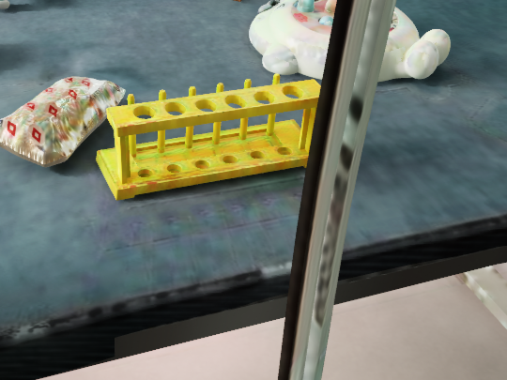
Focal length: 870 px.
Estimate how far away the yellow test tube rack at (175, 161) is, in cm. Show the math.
Real size ≈ 9.2 cm
Edge pixels: (203, 94), (218, 180)
Size in the image = √((218 - 203)² + (180 - 94)²) = 87 px
Distance from the camera = focal length · real size / size in the image = 870 · 9.2 / 87 = 92.0 cm
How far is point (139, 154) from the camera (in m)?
0.936
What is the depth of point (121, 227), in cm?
85.1
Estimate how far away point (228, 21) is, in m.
1.224
